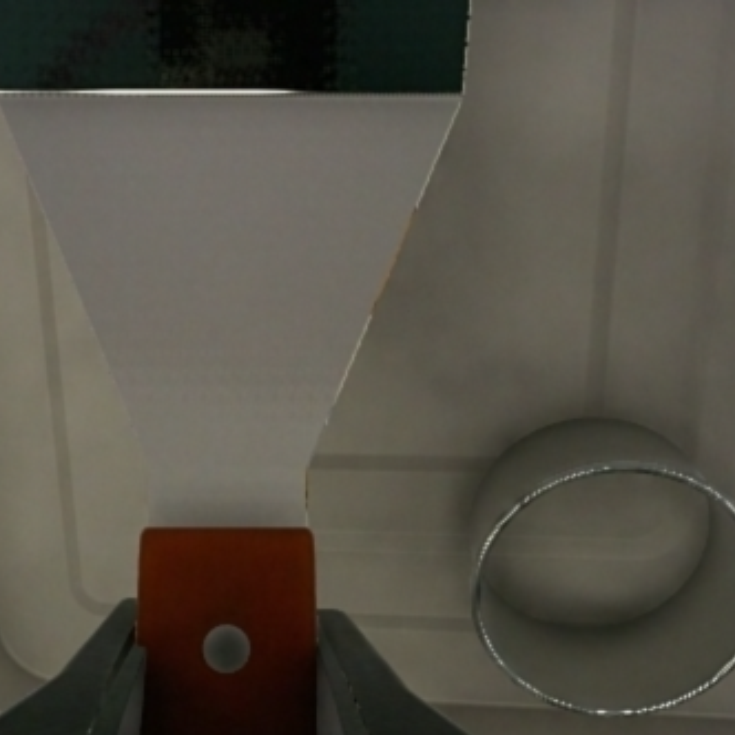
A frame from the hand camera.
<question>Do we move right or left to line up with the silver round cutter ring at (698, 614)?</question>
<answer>right</answer>
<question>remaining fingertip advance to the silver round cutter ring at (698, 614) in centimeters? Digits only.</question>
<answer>4.9</answer>
